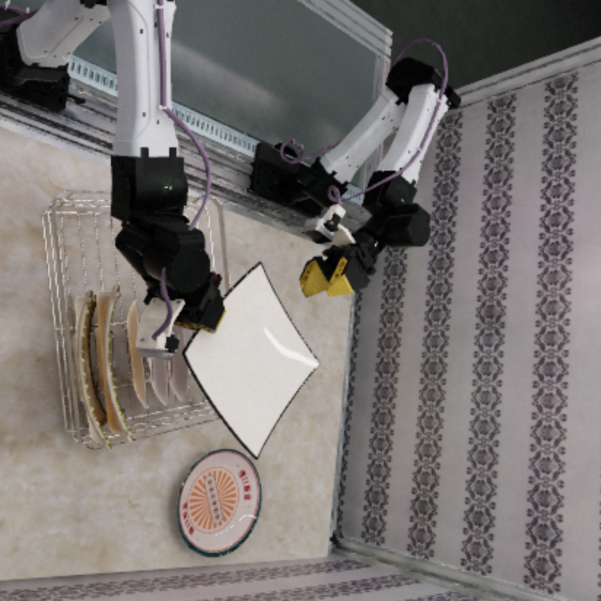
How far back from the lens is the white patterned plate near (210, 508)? About 123.6 centimetres
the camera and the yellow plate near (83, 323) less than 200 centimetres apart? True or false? True
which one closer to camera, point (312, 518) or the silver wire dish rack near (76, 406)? The silver wire dish rack near (76, 406)
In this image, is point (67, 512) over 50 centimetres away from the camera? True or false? True
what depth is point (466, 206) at About 146.2 centimetres
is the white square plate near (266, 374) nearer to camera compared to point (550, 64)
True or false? True
